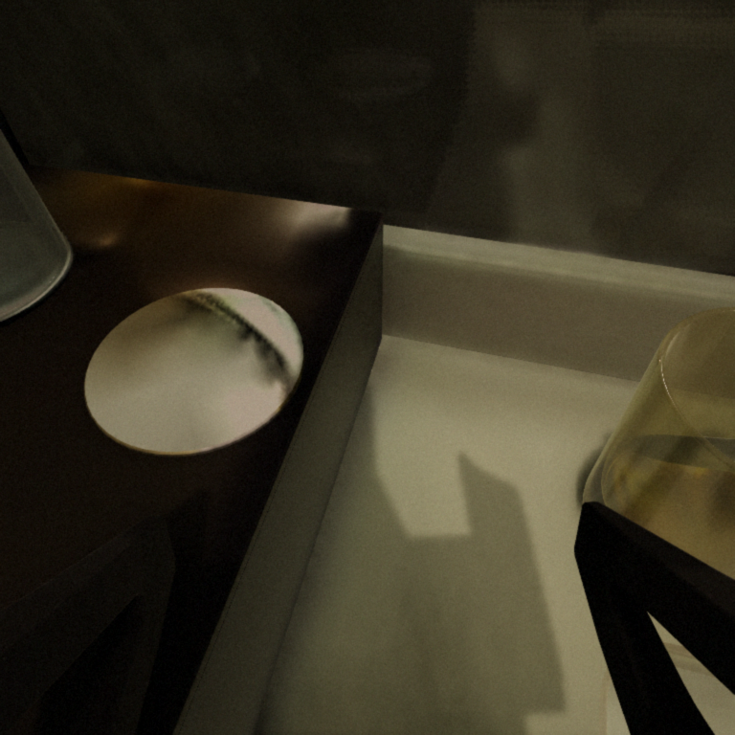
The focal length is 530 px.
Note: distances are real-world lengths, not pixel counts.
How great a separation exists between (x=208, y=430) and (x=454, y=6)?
162mm

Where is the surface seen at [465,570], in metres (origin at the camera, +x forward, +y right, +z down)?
(0.209, 0.038, 0.080)

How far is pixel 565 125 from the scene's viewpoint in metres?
0.200

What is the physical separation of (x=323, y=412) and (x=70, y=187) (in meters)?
0.165

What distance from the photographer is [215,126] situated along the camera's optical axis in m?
0.239

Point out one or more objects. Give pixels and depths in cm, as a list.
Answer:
- silver disc (184, 373): 16.8 cm

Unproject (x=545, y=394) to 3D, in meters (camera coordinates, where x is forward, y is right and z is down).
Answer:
(0.263, 0.088, 0.013)

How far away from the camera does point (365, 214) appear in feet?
0.743

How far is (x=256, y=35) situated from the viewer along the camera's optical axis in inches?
8.07

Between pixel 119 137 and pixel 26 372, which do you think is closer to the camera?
pixel 26 372

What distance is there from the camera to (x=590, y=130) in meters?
0.199

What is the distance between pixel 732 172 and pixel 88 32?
261mm

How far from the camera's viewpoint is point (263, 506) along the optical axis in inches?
5.58

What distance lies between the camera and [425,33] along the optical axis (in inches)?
7.45

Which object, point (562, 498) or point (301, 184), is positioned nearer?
point (562, 498)

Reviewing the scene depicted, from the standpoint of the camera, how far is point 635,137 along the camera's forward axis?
19.7 centimetres

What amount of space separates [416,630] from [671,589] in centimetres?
13.8

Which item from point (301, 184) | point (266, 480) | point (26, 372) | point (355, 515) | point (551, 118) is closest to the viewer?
point (266, 480)
